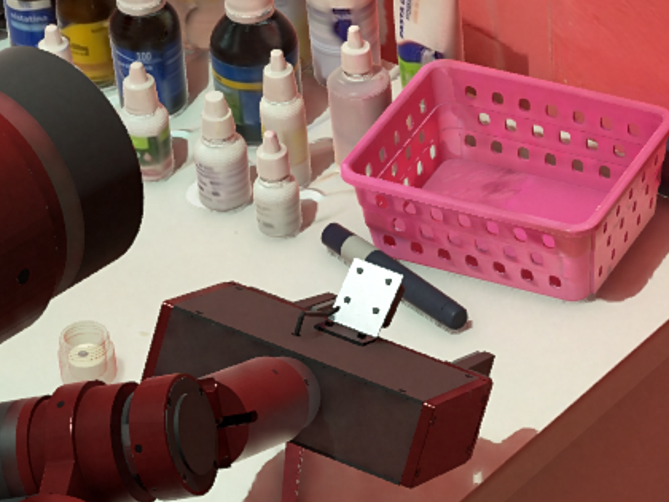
What's the depth to the pink plastic basket at (494, 225), in centimeters? Tell me briefly.
Estimated at 240 cm.

How far is the pink plastic basket at (494, 225) to pixel (650, 445), in centimeters? Tell me briefly.
It's about 15 cm.

Which is the far one, pixel (102, 174) or the small clear plastic cylinder at (85, 343)? Tell me briefly.
Looks like the small clear plastic cylinder at (85, 343).

Pixel (19, 51) and pixel (650, 445): which one is nearer to the camera? Tell me briefly.
Pixel (19, 51) is in front.

Say whether pixel (465, 153) sits closer to the lens than pixel (117, 391) does.
no

Pixel (102, 174) is how far from the small clear plastic cylinder at (85, 343), in centimeters? Tell me briefly.
They're about 63 cm apart.

